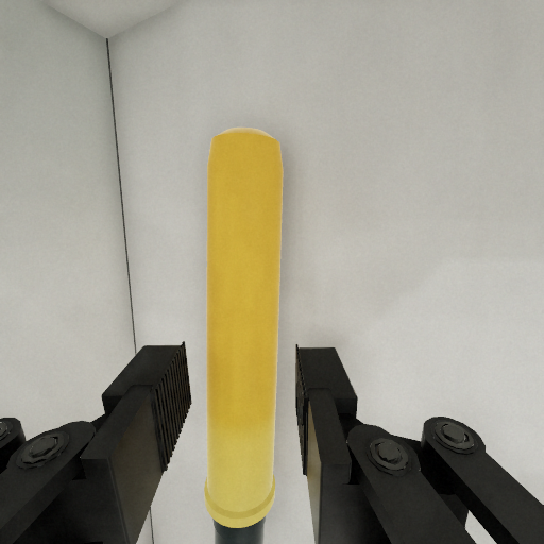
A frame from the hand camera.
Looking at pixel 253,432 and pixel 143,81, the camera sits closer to pixel 253,432.
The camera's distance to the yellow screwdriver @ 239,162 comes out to 0.060 m.
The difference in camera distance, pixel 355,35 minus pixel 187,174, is -0.028 m.
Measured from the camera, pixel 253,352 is 0.067 m away.
